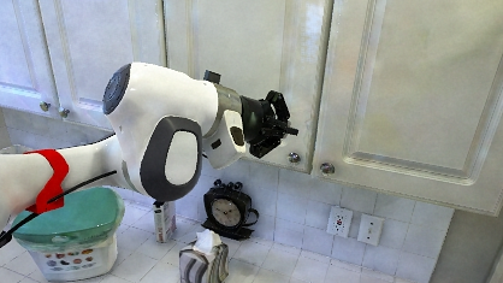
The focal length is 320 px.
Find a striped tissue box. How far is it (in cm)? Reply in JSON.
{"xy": [195, 271], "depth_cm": 96.2}
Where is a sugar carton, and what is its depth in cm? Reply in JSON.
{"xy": [165, 216], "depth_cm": 115.9}
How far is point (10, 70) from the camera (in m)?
0.948
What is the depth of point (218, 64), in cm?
70.7
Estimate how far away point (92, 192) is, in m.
1.043
